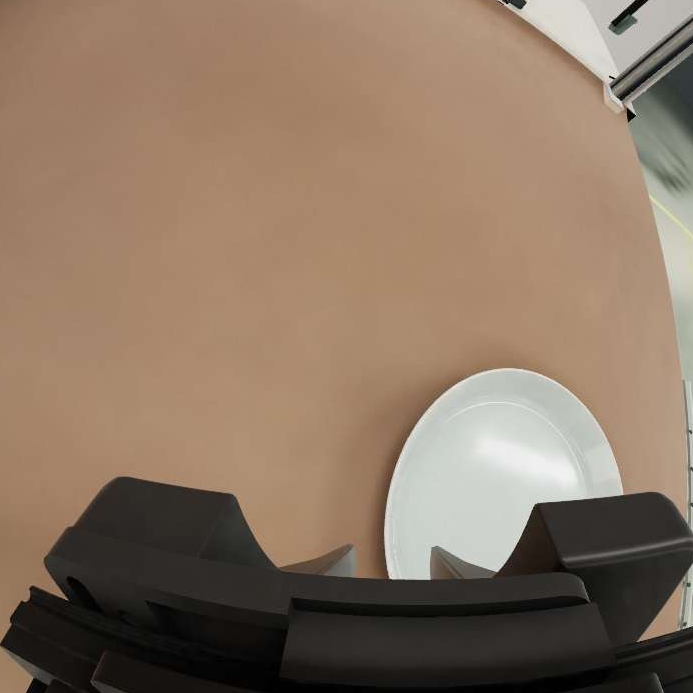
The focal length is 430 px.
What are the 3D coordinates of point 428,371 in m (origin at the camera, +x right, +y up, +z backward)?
(0.047, -0.015, -0.247)

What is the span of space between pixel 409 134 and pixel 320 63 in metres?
0.099

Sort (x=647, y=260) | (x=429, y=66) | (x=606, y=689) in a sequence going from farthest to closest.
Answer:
(x=647, y=260) → (x=429, y=66) → (x=606, y=689)

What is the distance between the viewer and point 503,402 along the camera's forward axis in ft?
0.840

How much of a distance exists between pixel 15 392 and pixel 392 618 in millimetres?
204

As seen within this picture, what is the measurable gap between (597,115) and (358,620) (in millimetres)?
710

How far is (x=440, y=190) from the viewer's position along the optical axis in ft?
0.992

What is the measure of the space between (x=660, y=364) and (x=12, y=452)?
50.5 centimetres

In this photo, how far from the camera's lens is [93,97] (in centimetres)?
22.0

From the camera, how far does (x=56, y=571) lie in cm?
3.9

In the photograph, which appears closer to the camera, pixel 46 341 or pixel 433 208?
pixel 46 341

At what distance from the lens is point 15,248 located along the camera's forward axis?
179 millimetres

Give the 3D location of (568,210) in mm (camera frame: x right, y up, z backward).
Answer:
(214, 133, -367)

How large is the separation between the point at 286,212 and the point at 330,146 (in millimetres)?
70

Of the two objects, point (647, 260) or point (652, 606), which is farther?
point (647, 260)

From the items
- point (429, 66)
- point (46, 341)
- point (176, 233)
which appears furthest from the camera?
point (429, 66)

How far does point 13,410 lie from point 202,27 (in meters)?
0.307

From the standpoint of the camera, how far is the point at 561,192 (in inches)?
14.70

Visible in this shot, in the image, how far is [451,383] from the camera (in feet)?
0.820

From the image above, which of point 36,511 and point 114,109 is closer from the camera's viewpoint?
point 36,511

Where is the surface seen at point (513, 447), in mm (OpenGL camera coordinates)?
(101, -63, -247)

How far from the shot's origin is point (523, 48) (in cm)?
49.0

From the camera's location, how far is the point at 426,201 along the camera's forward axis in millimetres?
292
